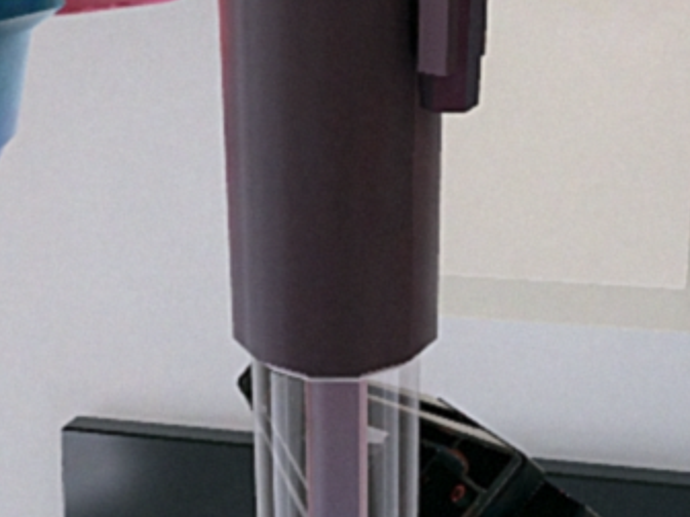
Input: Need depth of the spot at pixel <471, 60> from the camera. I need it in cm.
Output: ~6.6 centimeters
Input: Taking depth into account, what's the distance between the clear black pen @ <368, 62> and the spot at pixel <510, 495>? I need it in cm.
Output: ~39.7 centimeters
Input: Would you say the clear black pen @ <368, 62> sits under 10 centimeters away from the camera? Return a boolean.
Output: true
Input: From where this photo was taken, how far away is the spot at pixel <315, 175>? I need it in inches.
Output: ~2.7 inches
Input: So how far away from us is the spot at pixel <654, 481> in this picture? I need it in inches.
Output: ~76.1 inches
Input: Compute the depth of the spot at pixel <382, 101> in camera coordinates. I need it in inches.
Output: ~2.6 inches
